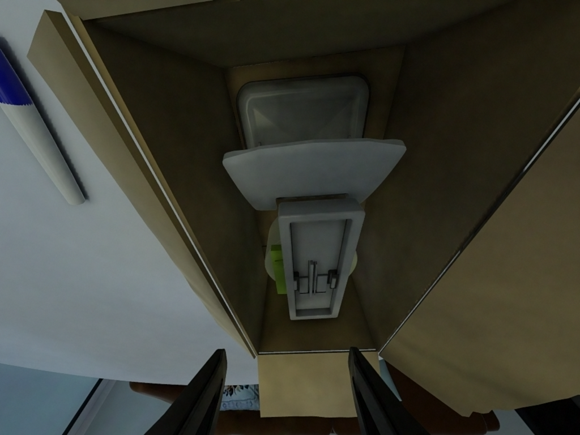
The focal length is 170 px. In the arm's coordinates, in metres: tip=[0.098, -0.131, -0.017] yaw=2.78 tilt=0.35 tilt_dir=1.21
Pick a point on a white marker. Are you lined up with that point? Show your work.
White marker: pixel (60, 174)
Where the gripper would land: (289, 268)
Offset right in the picture ≈ -0.221 m
Offset up in the picture ≈ 0.055 m
Picture right, in the arm's axes = (cos(yaw), sin(yaw)) = (cos(2.78), sin(2.78)) = (-0.935, 0.354)
Picture up, in the arm's axes = (-sin(yaw), cos(yaw)) = (-0.354, -0.935)
Move = offset right · picture right + offset up · picture up = -0.221 · (-0.935, 0.354) + 0.055 · (-0.354, -0.935) = (0.187, -0.130) m
Goal = tip + move = (0.098, -0.131) + (0.187, -0.130) = (0.285, -0.261) m
Length of the move = √(0.187² + (-0.130)²) = 0.228 m
Lined up (within 0.02 m)? 0.228 ≥ 0.02, so no
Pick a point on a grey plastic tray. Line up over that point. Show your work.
Grey plastic tray: pixel (326, 230)
Where the gripper would land: (289, 268)
Offset right in the picture ≈ 0.029 m
Offset up in the picture ≈ 0.034 m
Picture right, in the arm's axes = (cos(yaw), sin(yaw)) = (cos(2.78), sin(2.78)) = (-0.935, 0.354)
Picture up, in the arm's axes = (-sin(yaw), cos(yaw)) = (-0.354, -0.935)
Move = offset right · picture right + offset up · picture up = 0.029 · (-0.935, 0.354) + 0.034 · (-0.354, -0.935) = (-0.039, -0.022) m
Goal = tip + move = (0.098, -0.131) + (-0.039, -0.022) = (0.059, -0.153) m
Length of the move = √((-0.039)² + (-0.022)²) = 0.045 m
Lined up before moving (within 0.02 m)? 0.045 ≥ 0.02, so no
